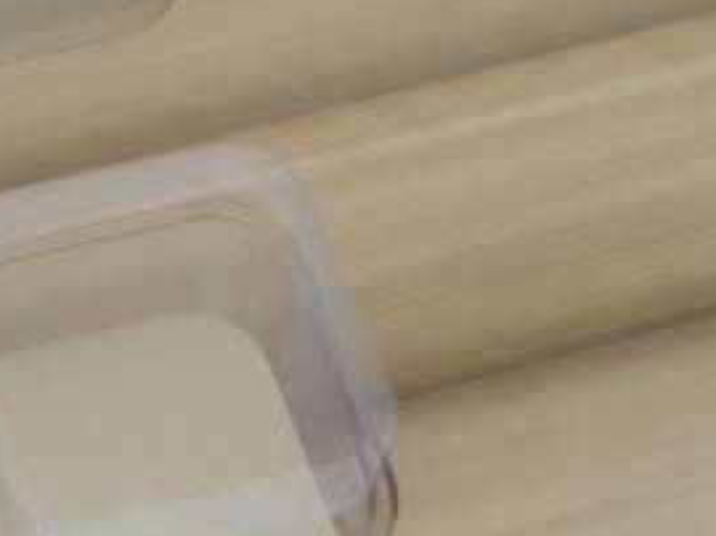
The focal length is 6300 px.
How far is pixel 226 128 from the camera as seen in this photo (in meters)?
0.942

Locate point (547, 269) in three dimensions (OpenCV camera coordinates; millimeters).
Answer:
(29, 0, 971)

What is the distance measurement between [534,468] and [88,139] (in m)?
0.098

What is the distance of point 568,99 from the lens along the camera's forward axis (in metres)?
0.928

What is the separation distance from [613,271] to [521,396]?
0.089 feet

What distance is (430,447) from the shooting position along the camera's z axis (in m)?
0.986

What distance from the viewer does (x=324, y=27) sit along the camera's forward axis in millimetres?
954

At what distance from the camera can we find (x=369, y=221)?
936mm

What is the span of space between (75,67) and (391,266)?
56 mm

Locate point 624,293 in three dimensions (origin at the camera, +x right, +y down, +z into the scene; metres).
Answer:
(0.042, 0.004, 0.988)

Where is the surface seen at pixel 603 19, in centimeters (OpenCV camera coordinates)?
(3.7, -3.8, 96.2)

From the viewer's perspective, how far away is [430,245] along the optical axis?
0.950m

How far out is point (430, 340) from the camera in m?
0.977

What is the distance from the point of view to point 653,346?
1.002 metres

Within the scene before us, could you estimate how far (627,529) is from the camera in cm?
98.3
